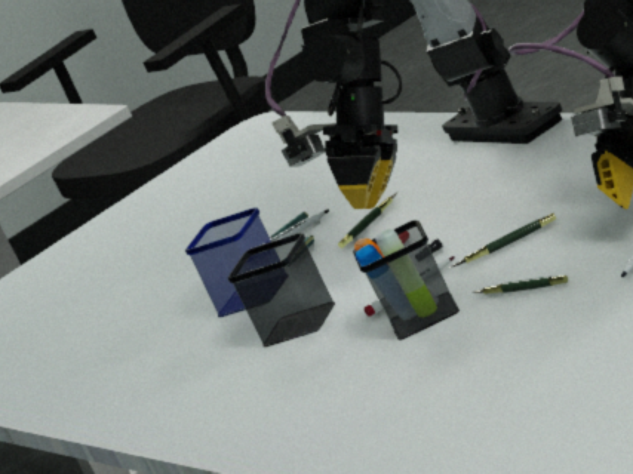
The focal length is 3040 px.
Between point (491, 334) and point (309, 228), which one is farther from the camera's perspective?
point (309, 228)

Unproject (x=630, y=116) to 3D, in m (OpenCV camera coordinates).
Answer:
(0.351, -0.135, 3.389)

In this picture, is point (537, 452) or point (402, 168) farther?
point (402, 168)

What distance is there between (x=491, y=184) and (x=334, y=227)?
0.239 metres

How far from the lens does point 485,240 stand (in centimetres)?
363.8

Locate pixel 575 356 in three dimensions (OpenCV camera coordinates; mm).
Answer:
(272, 125, 3185)

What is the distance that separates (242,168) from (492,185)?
0.662 meters

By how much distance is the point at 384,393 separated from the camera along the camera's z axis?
3.332m

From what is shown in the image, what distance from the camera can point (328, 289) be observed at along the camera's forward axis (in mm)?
3731

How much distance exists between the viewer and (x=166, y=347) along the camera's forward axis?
380.5 cm

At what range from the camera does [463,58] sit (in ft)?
12.821

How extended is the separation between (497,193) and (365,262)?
399 millimetres

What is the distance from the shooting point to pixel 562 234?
353.8 cm

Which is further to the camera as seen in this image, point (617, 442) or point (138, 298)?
point (138, 298)

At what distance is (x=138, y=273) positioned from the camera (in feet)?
13.596

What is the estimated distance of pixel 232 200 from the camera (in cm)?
426.0

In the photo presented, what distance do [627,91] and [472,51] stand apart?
52.1cm
